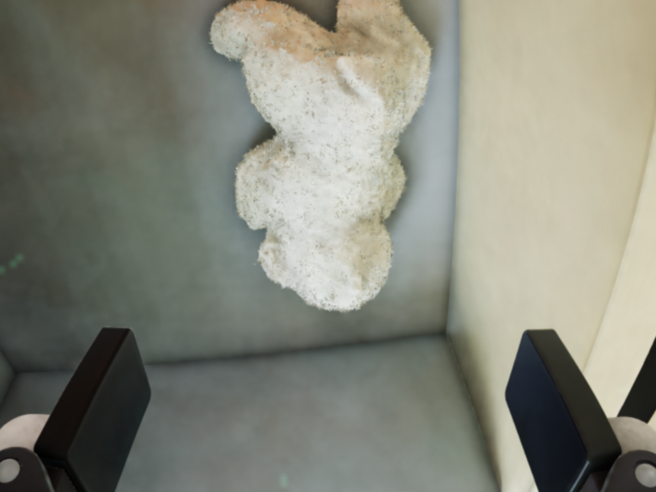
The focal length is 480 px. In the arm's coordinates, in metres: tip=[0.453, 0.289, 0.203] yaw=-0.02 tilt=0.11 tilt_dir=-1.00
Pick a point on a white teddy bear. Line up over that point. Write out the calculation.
White teddy bear: at (306, 95)
Going straight down, the gripper lands at: (312, 139)
Offset right in the image ~ -0.002 m
Offset up in the image ~ 0.023 m
Image right, in the arm's axes = (cos(yaw), sin(yaw)) = (cos(-0.02), sin(-0.02)) = (1.000, -0.020)
Image up, in the arm's axes = (-sin(yaw), cos(yaw)) = (0.020, 1.000)
Move = offset right * image right + offset up * image up = -0.002 * (1.000, -0.020) + 0.023 * (0.020, 1.000) = (-0.002, 0.023) m
Goal = tip + move = (0.453, 0.289) + (-0.002, 0.023) = (0.451, 0.312) m
Distance to move = sqrt((-0.002)**2 + 0.023**2) = 0.023 m
Lined up before the move (within 0.02 m)? 0.023 >= 0.02, so no
